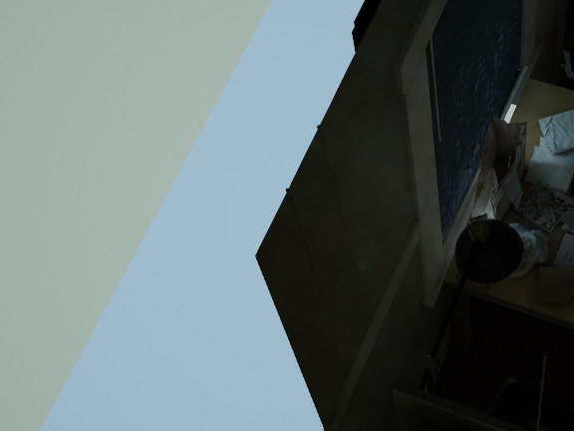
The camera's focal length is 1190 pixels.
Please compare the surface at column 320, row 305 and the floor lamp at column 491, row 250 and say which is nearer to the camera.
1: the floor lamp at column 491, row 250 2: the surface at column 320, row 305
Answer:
2: the surface at column 320, row 305
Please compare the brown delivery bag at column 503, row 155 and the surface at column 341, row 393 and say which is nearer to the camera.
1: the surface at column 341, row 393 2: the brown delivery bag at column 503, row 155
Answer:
1: the surface at column 341, row 393
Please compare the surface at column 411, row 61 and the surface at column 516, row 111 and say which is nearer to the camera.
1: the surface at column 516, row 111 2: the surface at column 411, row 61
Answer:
2: the surface at column 411, row 61
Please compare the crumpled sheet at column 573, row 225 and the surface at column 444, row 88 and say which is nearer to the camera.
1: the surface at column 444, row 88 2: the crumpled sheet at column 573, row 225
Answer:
1: the surface at column 444, row 88
